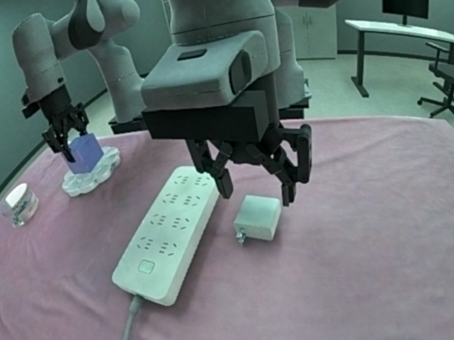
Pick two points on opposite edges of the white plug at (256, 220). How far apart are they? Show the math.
Actual span ≈ 5.3 cm
Endpoints: (237, 215), (276, 226)
Span in pixels = √((276 − 237)² + (226 − 215)²) = 41 px
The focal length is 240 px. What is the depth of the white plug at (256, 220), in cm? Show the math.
Distance = focal length × actual span / span in pixels = 240 × 5.3 / 41 = 31.0 cm
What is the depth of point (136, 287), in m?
0.236
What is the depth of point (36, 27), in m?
0.250
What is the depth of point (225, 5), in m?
0.132
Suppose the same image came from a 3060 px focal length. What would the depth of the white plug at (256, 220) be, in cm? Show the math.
Distance = focal length × actual span / span in pixels = 3060 × 5.3 / 41 = 395.6 cm
